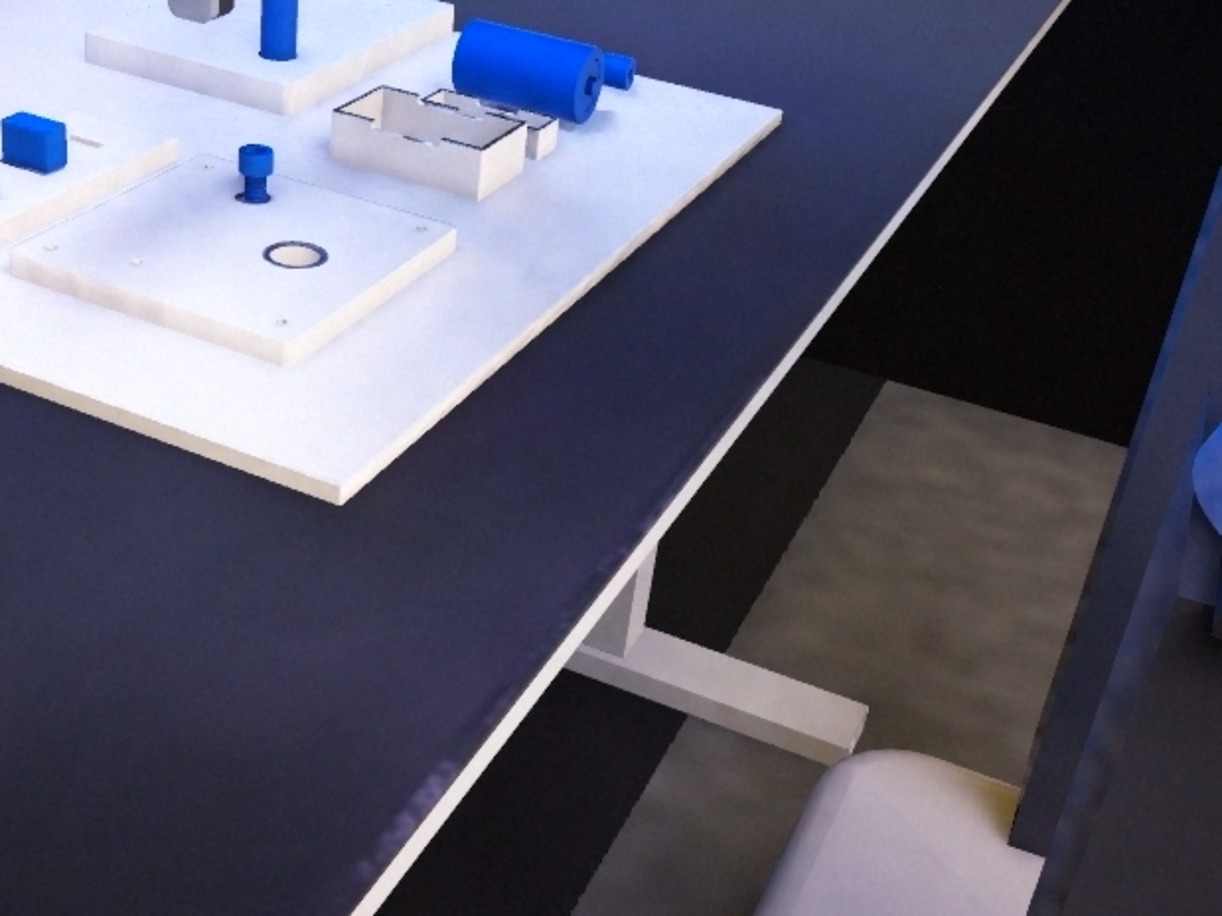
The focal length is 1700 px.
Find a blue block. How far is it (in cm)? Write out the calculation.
Position in the image: (30, 133)
Endpoints: (2, 133), (66, 151)
Apparent size = √((66 - 2)² + (151 - 133)²) = 66 px
Real size ≈ 2.4 cm
Distance from the camera = focal length × real size / apparent size = 1700 × 2.4 / 66 = 61.8 cm
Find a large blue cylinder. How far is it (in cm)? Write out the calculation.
Position in the image: (563, 77)
Endpoints: (454, 52), (602, 89)
Apparent size = √((602 - 454)² + (89 - 52)²) = 153 px
Real size ≈ 6.5 cm
Distance from the camera = focal length × real size / apparent size = 1700 × 6.5 / 153 = 72.2 cm
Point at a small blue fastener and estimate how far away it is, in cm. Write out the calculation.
Position in the image: (259, 160)
Endpoints: (256, 144), (256, 203)
Apparent size = 203 - 144 = 59 px
Real size ≈ 2.1 cm
Distance from the camera = focal length × real size / apparent size = 1700 × 2.1 / 59 = 60.5 cm
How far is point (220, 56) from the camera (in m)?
0.725
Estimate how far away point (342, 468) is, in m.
0.474
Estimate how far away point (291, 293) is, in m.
0.547
